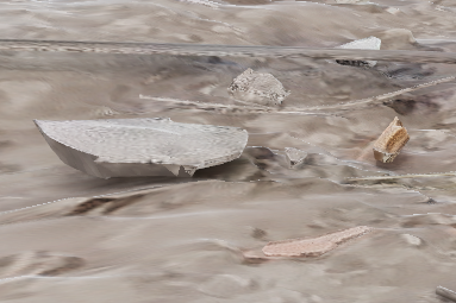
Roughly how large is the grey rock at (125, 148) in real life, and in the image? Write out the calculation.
Actual span ≈ 17.6 cm
Edges: (52, 150), (244, 145)
Apparent span = sqrt((244 - 52)^2 + (150 - 145)^2) = 192 px
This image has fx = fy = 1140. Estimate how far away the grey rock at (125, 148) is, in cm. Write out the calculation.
Distance = focal length * actual span / apparent span = 1140 * 17.6 / 192 = 104.5 cm
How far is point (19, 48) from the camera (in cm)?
115.9
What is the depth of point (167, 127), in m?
1.034
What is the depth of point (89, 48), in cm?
116.1
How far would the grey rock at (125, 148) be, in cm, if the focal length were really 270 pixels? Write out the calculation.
Distance = focal length * actual span / apparent span = 270 * 17.6 / 192 = 24.8 cm
